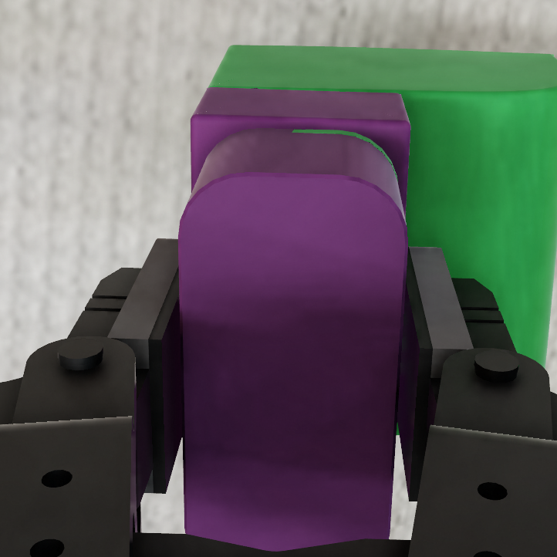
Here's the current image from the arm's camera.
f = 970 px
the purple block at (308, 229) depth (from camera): 11.8 cm
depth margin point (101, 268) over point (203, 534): 12.1 cm
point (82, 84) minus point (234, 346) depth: 11.3 cm
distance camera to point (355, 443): 12.9 cm
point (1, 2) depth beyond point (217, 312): 10.9 cm
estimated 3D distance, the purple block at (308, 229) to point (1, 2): 14.6 cm
